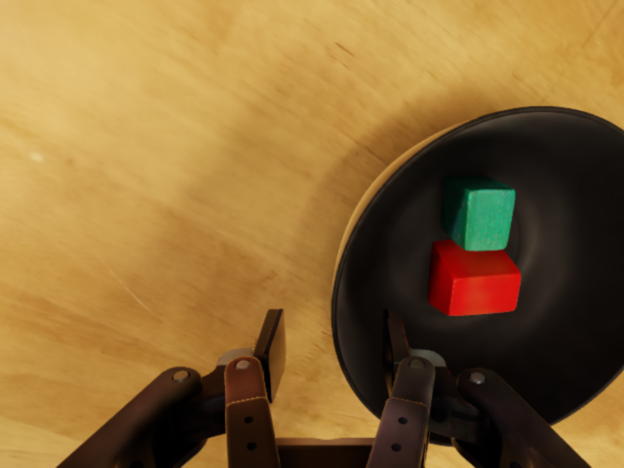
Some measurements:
Q1. 9 centimeters wide hole, the green cube at (482, 212) pass or not
A1. Yep.

Q2. From the green cube at (482, 212), how far is the red cube at (468, 279)? Report lengths in centimeters. Digits only.
A2. 3.6

Q3. So how far away from us is the red cube at (468, 279) in this picture? Report lengths in centimeters. Digits only.
A3. 22.1

